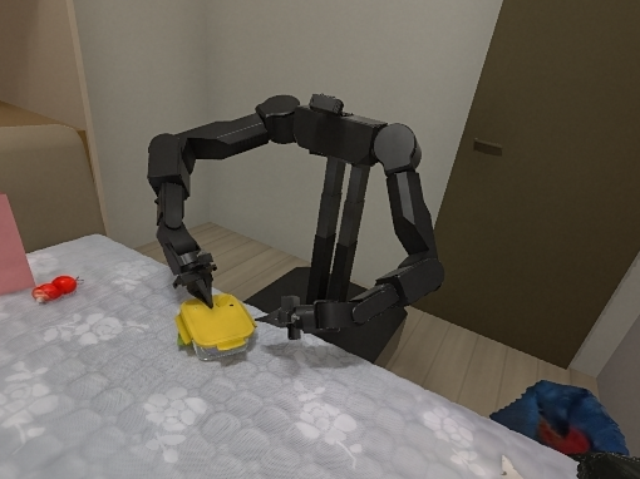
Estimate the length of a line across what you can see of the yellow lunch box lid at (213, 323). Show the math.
Real size ≈ 17.3 cm
Edge pixels: (178, 330), (250, 316)
Size in the image = √((250 - 178)² + (330 - 316)²) = 73 px
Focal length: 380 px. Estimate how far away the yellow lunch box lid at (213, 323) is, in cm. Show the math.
Distance = focal length · real size / size in the image = 380 · 17.3 / 73 = 90.1 cm
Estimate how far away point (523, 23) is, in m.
1.489
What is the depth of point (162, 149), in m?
1.044
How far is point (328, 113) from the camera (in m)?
1.029
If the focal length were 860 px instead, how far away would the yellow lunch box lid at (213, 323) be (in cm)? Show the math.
Distance = focal length · real size / size in the image = 860 · 17.3 / 73 = 203.8 cm
